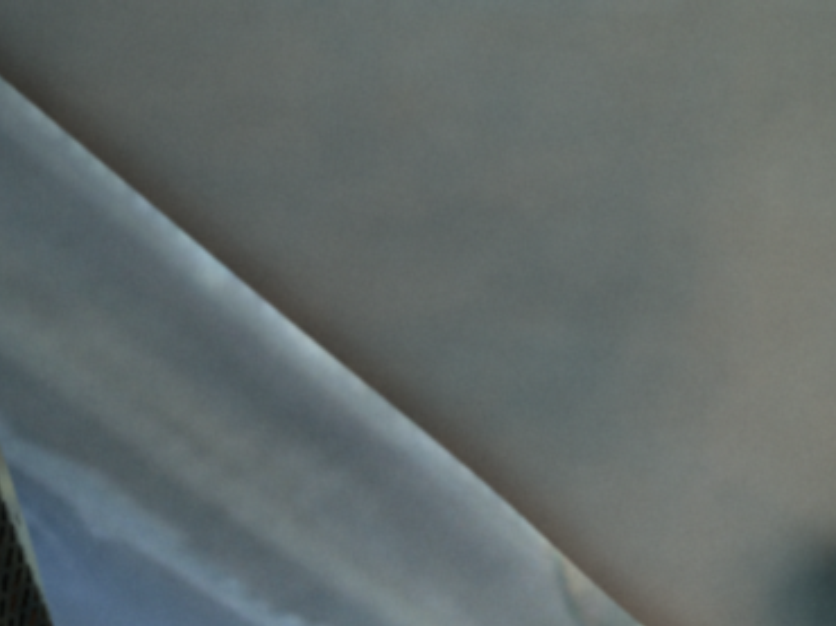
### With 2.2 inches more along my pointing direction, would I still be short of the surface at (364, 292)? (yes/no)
no

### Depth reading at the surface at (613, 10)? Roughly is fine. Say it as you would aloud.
five inches

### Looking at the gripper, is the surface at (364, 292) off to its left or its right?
left

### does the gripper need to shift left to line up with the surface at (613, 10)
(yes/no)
no

